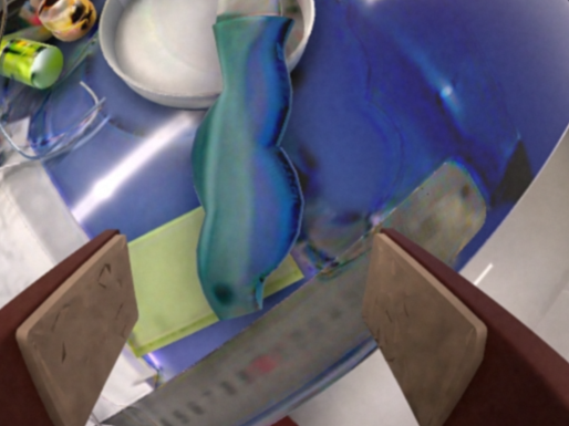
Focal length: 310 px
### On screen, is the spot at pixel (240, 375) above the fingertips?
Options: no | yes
no

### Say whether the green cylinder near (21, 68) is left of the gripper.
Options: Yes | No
Yes

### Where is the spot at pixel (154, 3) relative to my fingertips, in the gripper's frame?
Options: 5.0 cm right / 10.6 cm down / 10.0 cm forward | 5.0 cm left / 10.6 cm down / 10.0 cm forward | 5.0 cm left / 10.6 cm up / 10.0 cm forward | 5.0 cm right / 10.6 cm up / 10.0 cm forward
5.0 cm left / 10.6 cm up / 10.0 cm forward

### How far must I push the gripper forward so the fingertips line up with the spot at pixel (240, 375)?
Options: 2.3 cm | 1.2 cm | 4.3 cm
4.3 cm

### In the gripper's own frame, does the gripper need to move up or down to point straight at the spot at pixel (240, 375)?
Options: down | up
down

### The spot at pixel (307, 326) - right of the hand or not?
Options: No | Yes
Yes

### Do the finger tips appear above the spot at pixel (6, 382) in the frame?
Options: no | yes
yes

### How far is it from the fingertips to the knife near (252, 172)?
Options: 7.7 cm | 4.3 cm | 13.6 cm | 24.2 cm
4.3 cm

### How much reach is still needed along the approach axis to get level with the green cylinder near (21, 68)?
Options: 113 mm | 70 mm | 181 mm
70 mm

